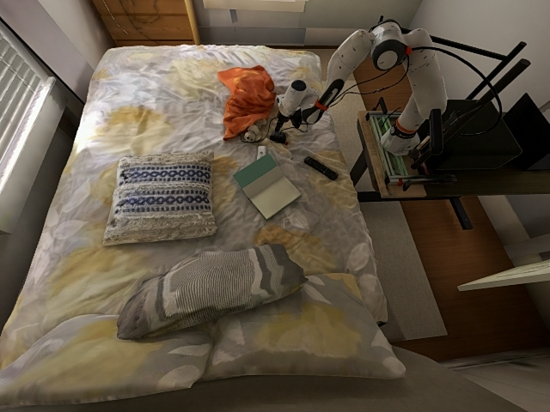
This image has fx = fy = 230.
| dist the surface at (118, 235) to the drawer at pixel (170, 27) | 2.33 metres. |
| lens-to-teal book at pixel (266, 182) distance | 1.25 metres. |
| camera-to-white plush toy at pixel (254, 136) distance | 1.38 metres. |
